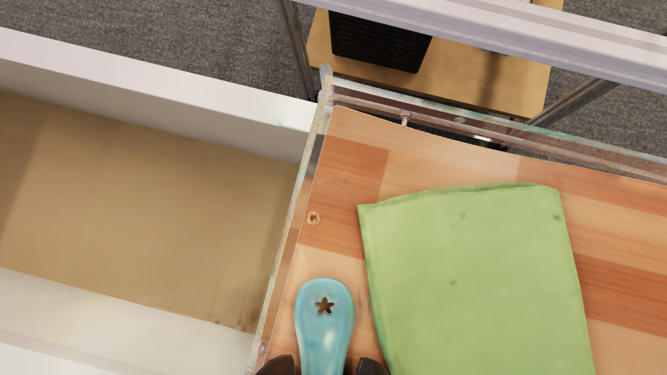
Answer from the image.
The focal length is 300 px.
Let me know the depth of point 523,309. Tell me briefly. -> Close to 13.9 cm.
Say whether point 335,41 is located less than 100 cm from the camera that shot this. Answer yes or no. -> Yes
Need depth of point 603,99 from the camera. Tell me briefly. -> Roughly 69.9 cm.
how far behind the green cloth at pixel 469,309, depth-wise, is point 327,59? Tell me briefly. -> 42.3 cm farther.
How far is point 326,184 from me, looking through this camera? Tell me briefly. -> 16.0 cm, roughly.
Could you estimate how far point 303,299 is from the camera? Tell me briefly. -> I'd estimate 14.0 cm.
